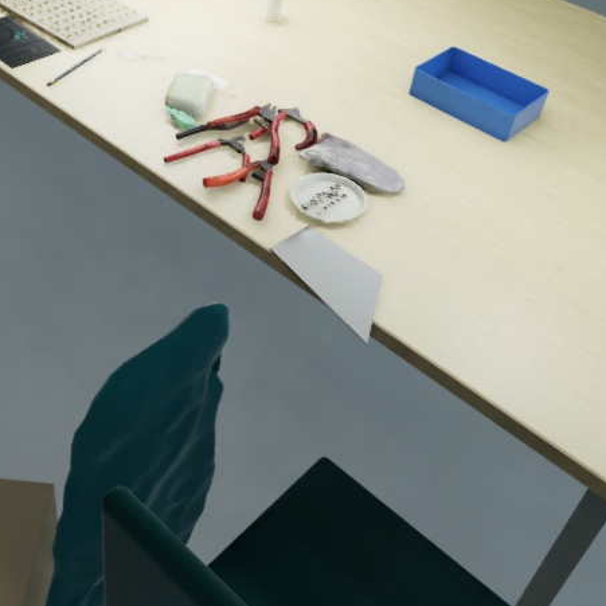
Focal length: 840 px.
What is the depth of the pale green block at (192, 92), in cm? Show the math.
Real span ~ 7.4 cm
Endpoints: (170, 84), (209, 99)
Apparent span = sqrt((209 - 170)**2 + (99 - 84)**2) = 42 px
Distance = focal length * real span / apparent span = 840 * 7.4 / 42 = 148.0 cm
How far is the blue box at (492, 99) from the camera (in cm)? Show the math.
Real span ~ 23.3 cm
Endpoints: (418, 65), (534, 119)
Apparent span = sqrt((534 - 418)**2 + (119 - 65)**2) = 128 px
Distance = focal length * real span / apparent span = 840 * 23.3 / 128 = 152.9 cm
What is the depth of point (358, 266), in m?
1.184
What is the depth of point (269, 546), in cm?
115.0
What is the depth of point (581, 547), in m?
1.185
